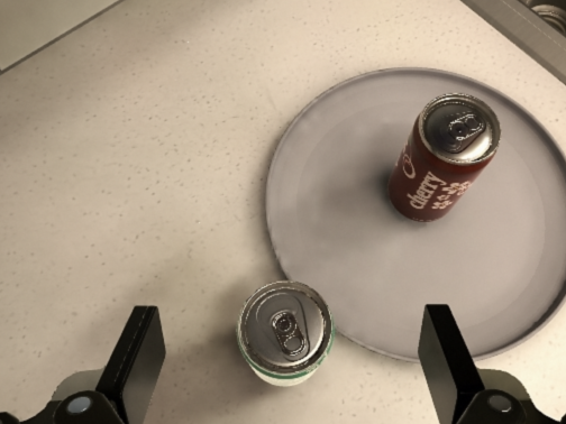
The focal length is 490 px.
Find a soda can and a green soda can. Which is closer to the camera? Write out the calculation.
Soda can: at (441, 157), depth ~ 31.0 cm
Green soda can: at (283, 334), depth ~ 27.5 cm
Comparison: 27.5 < 31.0
Closer: green soda can
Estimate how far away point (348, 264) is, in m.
0.40
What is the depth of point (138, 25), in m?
0.47
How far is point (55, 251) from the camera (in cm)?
39.5
